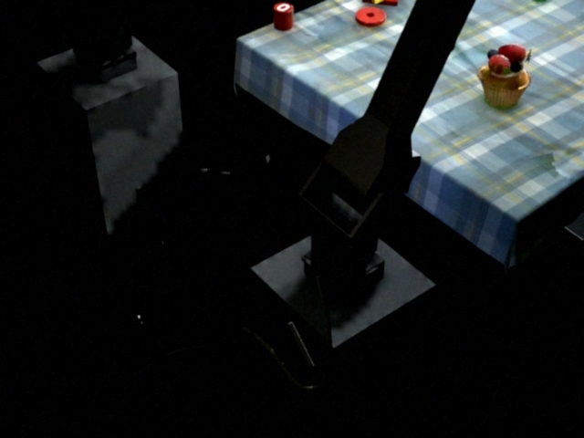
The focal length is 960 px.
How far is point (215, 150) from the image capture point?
204.8cm

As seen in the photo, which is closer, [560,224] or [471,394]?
[560,224]

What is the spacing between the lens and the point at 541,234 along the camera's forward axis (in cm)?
115.2

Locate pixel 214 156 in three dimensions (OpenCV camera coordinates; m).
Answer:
(-0.165, -0.134, 2.061)

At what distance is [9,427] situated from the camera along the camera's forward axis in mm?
1778

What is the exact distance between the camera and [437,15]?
865mm

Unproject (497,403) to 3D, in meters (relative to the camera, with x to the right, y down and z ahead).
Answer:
(0.388, 0.349, 1.821)

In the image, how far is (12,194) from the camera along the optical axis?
225.6cm

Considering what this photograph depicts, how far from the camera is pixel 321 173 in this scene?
3.131ft

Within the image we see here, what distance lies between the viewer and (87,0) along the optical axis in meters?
1.250

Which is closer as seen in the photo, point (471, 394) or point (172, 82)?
point (172, 82)

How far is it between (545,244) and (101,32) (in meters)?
1.240

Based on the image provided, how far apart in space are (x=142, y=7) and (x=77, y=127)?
0.522 meters

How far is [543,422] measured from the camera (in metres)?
1.791

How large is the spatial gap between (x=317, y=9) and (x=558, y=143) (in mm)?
433

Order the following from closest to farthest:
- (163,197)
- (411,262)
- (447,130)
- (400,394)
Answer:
(400,394), (447,130), (163,197), (411,262)

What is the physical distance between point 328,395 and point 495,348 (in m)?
0.981
